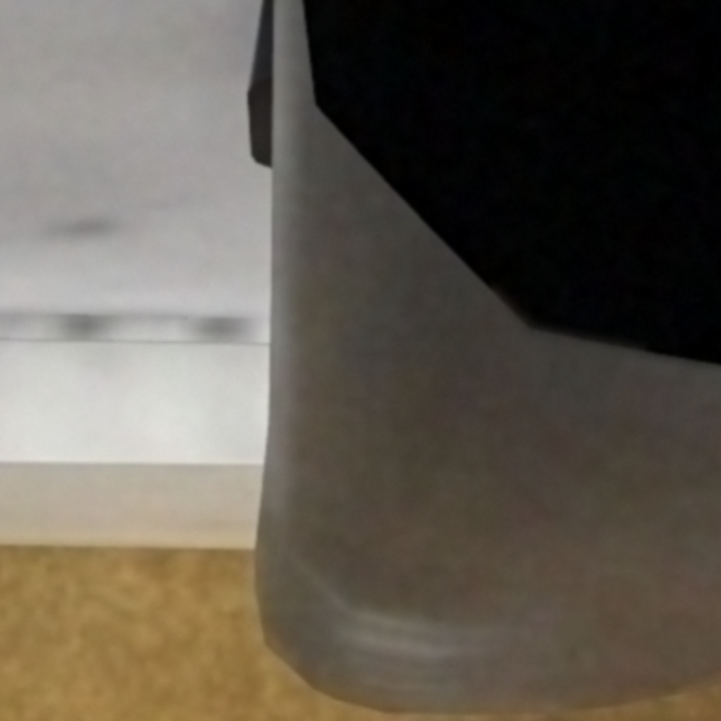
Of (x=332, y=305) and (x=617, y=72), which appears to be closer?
(x=332, y=305)

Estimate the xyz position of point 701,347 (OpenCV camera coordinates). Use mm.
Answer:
(21, -1, 100)

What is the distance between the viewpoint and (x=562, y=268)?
88mm

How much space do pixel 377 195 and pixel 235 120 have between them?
0.490 feet

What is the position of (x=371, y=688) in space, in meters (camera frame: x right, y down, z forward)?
(0.001, 0.017, 0.082)

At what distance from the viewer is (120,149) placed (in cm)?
17.3

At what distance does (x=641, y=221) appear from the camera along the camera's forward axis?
81mm

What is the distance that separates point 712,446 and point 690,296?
7.3 centimetres

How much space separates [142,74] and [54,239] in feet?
0.177

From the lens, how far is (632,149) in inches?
2.87

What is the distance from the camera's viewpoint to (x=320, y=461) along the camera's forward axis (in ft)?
0.124

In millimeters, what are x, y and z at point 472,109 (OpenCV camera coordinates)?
(5, -11, 68)

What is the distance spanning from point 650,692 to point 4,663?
1.343ft

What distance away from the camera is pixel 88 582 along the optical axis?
1.547ft

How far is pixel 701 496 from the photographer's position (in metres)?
0.025

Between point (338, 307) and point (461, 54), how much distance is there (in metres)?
0.040

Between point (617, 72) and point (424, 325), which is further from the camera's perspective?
point (617, 72)

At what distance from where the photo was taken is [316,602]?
0.062 meters

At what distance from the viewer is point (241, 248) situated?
20.8 cm
